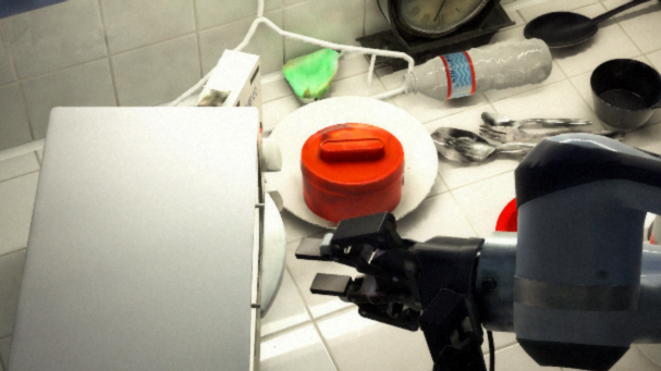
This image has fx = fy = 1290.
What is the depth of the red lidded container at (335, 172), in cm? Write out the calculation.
Actual size ≈ 11.9 cm
Edge pixels: (301, 176), (404, 166)
Size in pixels = √((404 − 301)² + (176 − 166)²) = 103 px
Depth = focal length × actual size ÷ size in pixels = 1290 × 11.9 ÷ 103 = 149.0 cm
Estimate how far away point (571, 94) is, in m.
1.64
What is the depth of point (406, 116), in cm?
158.9
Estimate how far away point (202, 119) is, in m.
1.35
